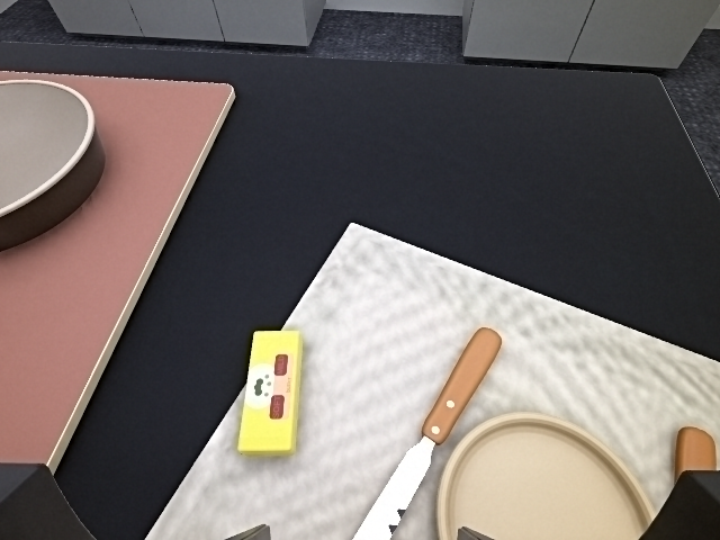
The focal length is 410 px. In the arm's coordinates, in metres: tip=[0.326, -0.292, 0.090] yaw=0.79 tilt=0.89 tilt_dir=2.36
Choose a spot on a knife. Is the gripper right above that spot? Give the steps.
Knife: pixel (471, 372)
Spot straight below the gripper: (365, 537)
Offset right in the image ≈ 0.073 m
Offset up in the image ≈ 0.097 m
Image right, in the arm's axes = (cos(yaw), sin(yaw)) = (cos(0.79), sin(0.79)) = (0.704, 0.710)
Image up, in the arm's axes = (-sin(yaw), cos(yaw)) = (-0.710, 0.704)
Move = offset right × image right + offset up × image up = 0.073 × (0.704, 0.710) + 0.097 × (-0.710, 0.704) = (-0.017, 0.120) m
Goal = tip + move = (0.326, -0.292) + (-0.017, 0.120) = (0.309, -0.172) m
Distance to move = √((-0.017)² + 0.120²) = 0.121 m
Lined up (within 0.02 m)? 0.121 ≥ 0.02, so no
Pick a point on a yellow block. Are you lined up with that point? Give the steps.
Yellow block: pixel (266, 406)
Spot straight below the gripper: (365, 537)
Offset right in the image ≈ -0.063 m
Offset up in the image ≈ 0.070 m
Image right, in the arm's axes = (cos(yaw), sin(yaw)) = (cos(0.79), sin(0.79)) = (0.704, 0.710)
Image up, in the arm's axes = (-sin(yaw), cos(yaw)) = (-0.710, 0.704)
Move = offset right × image right + offset up × image up = -0.063 × (0.704, 0.710) + 0.070 × (-0.710, 0.704) = (-0.094, 0.005) m
Goal = tip + move = (0.326, -0.292) + (-0.094, 0.005) = (0.232, -0.287) m
Distance to move = √((-0.094)² + 0.005²) = 0.094 m
Lined up (within 0.02 m)? 0.094 ≥ 0.02, so no
